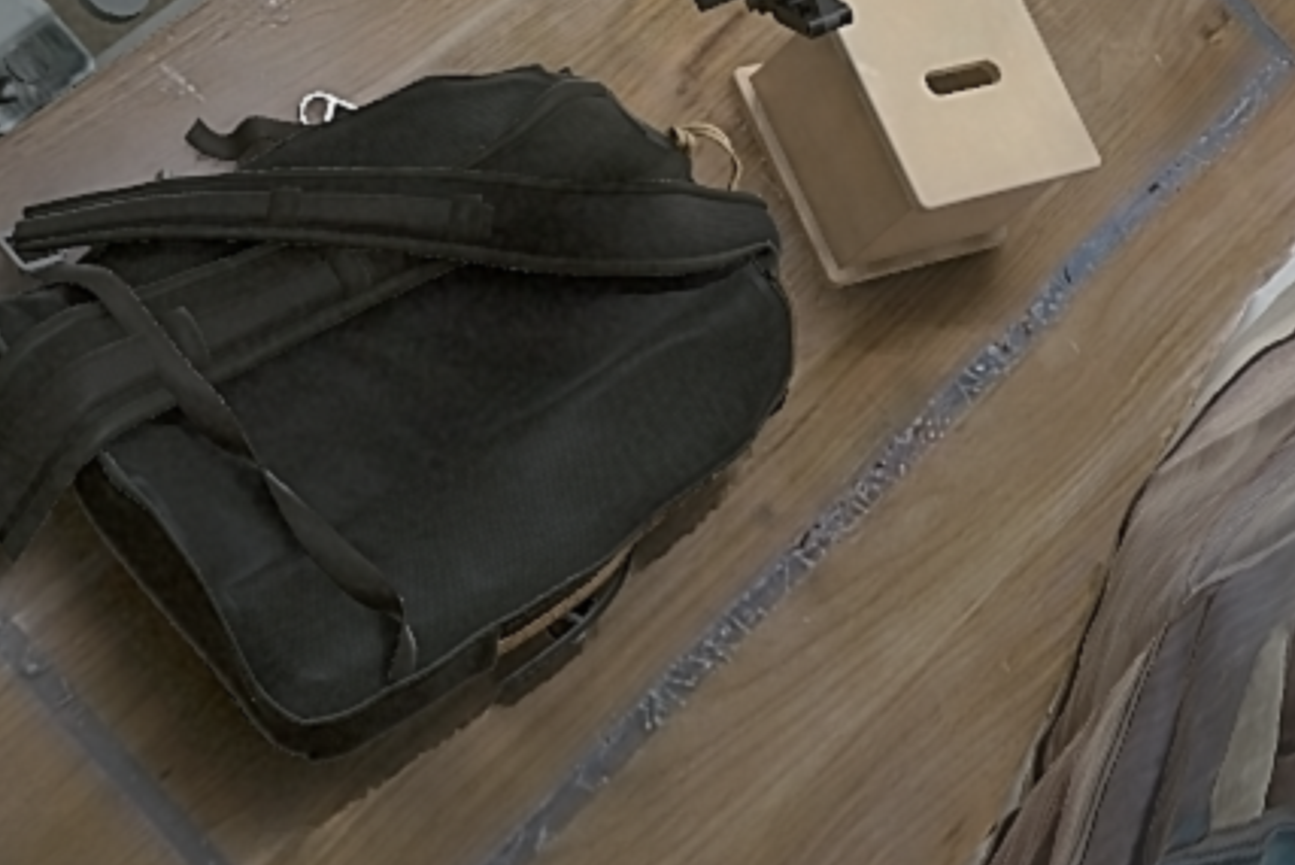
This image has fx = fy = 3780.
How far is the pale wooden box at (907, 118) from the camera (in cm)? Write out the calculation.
Actual size ≈ 18.5 cm
Edge pixels: (776, 181), (1048, 52)
Size in pixels = √((1048 − 776)² + (181 − 52)²) = 301 px
Distance = focal length × actual size / size in pixels = 3780 × 18.5 / 301 = 232.3 cm
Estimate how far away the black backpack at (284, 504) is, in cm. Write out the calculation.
Actual size ≈ 32.3 cm
Edge pixels: (182, 176), (360, 748)
Size in pixels = √((360 − 182)² + (748 − 176)²) = 599 px
Distance = focal length × actual size / size in pixels = 3780 × 32.3 / 599 = 203.8 cm
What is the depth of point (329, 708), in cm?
189.8
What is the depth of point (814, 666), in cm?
216.2
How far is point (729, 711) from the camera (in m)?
2.117
